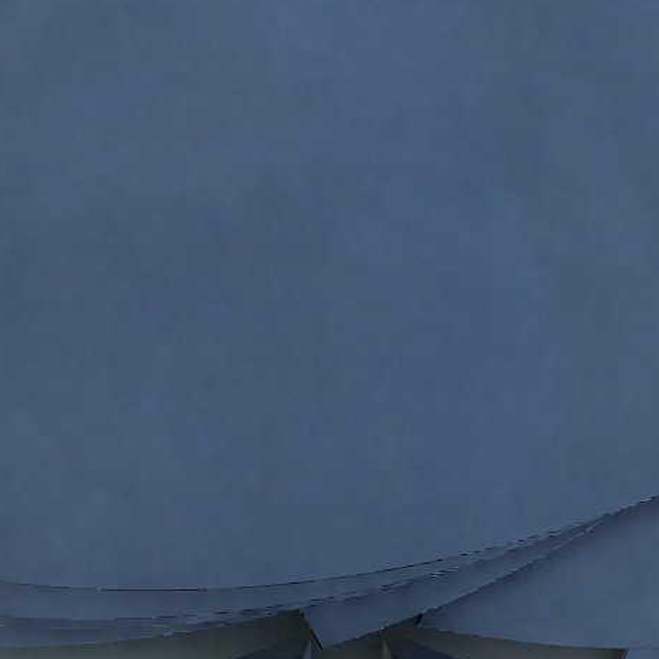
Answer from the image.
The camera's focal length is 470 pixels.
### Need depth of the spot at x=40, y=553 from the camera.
6.8 cm

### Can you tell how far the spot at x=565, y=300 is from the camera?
6.8 cm

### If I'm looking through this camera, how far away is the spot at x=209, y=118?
7.5 cm

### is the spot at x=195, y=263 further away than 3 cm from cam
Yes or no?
yes

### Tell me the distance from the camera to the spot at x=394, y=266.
7.0 cm

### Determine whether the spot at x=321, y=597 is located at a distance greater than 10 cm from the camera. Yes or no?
no

